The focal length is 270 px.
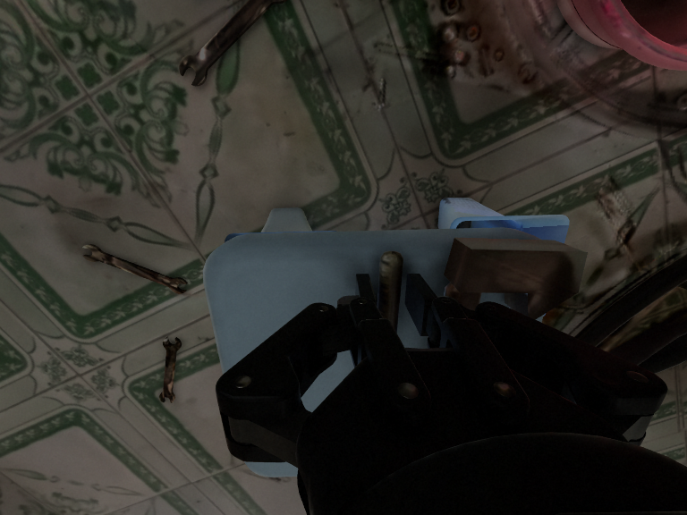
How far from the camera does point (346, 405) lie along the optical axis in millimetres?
73

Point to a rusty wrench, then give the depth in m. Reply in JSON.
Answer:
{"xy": [100, 255], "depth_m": 0.351}

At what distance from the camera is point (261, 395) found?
74 mm

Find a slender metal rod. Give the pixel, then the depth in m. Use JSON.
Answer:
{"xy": [385, 302], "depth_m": 0.170}

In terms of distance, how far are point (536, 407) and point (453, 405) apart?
0.022m

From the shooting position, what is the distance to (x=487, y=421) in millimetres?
69

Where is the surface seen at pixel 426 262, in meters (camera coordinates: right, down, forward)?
(0.055, 0.003, 0.177)

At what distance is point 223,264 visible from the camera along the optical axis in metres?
0.175

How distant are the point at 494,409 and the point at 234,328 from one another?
17.0cm

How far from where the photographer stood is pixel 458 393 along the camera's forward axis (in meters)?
0.077

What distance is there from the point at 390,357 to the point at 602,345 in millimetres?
497

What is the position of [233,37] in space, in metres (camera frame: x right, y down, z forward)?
(-0.114, -0.230, 0.277)

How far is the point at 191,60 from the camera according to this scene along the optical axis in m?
0.283

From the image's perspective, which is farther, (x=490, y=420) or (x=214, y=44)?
(x=214, y=44)

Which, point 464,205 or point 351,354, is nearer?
point 351,354

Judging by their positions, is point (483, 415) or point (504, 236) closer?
point (483, 415)

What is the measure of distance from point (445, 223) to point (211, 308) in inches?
9.62

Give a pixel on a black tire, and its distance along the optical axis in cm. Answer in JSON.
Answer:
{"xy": [655, 288], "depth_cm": 34.3}

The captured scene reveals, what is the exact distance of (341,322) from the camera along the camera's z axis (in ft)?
0.389

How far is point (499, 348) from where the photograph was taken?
0.414 ft
